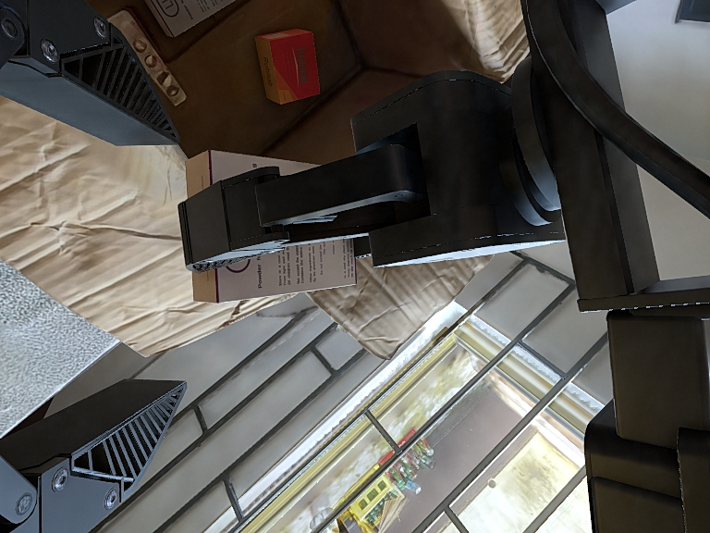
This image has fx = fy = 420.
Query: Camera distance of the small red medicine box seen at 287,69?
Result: Approximately 18.6 in
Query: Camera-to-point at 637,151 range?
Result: Approximately 4.3 in
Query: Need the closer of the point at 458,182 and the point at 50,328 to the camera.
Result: The point at 458,182
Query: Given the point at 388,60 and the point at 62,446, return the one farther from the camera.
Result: The point at 388,60
